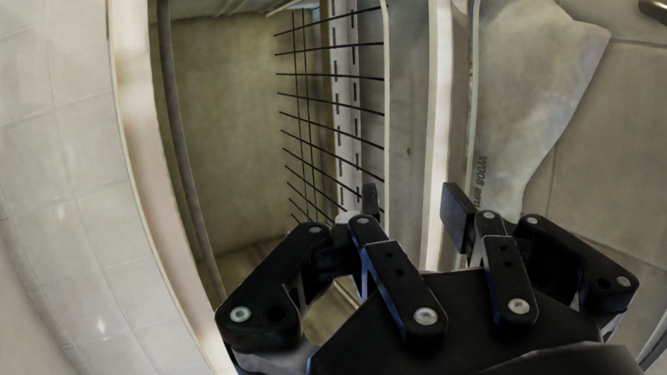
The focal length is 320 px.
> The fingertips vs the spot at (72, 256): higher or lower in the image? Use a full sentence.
The fingertips are higher in the image.
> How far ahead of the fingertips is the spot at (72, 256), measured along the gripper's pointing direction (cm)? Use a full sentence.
Ignoring sideways offset, the spot at (72, 256) is ahead of the fingertips along the approach axis by 10.1 centimetres.
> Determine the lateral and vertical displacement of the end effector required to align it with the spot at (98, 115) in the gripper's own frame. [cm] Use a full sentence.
The end effector points straight at the spot at (98, 115) after shifting 33.8 centimetres to the left and 3.3 centimetres up.
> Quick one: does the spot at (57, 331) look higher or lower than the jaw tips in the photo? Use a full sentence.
In the photo, the spot at (57, 331) appears lower than the jaw tips.
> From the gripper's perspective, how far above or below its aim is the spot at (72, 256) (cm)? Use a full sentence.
The up/down offset of the spot at (72, 256) from the tool axis, in the gripper frame, is 13.7 centimetres down.
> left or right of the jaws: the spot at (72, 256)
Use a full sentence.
Compared with the jaws, the spot at (72, 256) is off to the left.
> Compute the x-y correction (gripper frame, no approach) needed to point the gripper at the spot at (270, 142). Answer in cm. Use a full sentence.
The sideways and vertical offset from the gripper's axis to the spot at (270, 142) is 11.8 centimetres to the left and 1.9 centimetres down.
